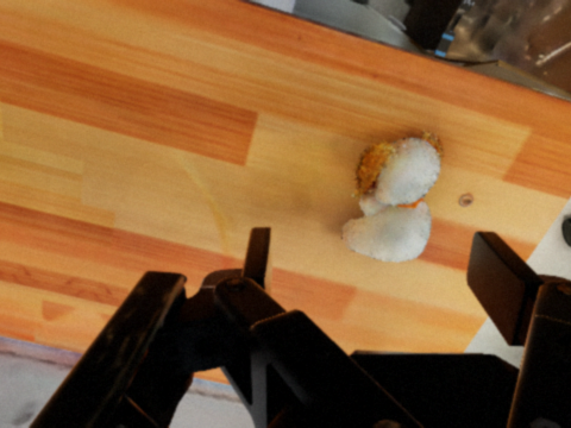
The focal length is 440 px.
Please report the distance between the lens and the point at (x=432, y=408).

8.1 cm

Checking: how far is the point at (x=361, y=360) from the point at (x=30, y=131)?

21.2 cm

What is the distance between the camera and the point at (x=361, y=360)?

9.2 cm

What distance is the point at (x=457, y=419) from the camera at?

7.9 cm

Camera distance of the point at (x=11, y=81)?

21.4 cm

